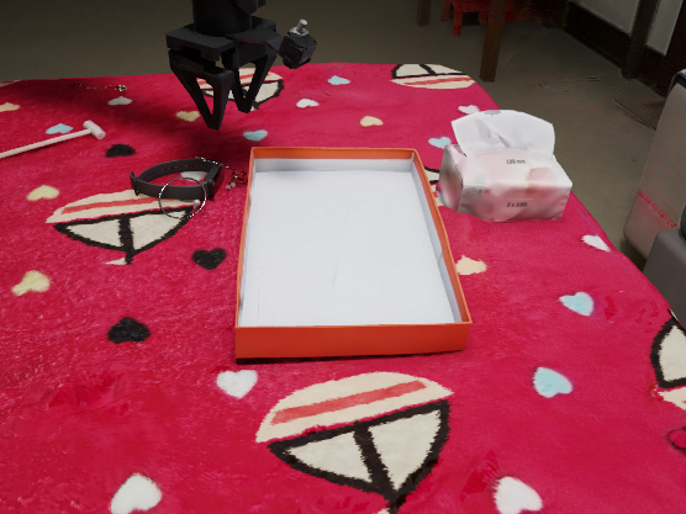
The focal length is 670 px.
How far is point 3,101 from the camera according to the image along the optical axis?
916mm

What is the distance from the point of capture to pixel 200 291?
61.9cm

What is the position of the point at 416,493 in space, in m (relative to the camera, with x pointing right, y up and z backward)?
(0.049, -0.157, -0.447)

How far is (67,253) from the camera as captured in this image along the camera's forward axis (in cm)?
65.0

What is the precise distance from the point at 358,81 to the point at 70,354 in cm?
62.9

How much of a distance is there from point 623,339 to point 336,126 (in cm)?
47.2

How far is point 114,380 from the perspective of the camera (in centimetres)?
53.3

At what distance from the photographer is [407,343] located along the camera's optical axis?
0.55 meters

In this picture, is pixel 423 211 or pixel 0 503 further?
pixel 423 211

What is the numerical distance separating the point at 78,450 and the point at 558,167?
52.6 cm

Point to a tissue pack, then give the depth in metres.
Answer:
[506, 184], 0.681 metres

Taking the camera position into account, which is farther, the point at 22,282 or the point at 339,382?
the point at 22,282

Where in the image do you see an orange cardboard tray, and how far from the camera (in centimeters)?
(305, 281), 62.1 centimeters

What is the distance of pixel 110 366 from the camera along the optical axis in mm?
538

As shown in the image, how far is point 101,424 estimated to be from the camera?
1.596 ft

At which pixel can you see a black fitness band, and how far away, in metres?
[219,174], 0.741 metres

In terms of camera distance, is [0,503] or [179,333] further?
[179,333]

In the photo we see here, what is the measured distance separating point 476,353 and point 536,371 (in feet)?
0.16

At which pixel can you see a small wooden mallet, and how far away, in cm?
(96, 131), 83.4 cm

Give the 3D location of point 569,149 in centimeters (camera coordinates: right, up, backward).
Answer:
(80.3, 38.1, -234.8)

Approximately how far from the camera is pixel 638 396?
52.0 cm
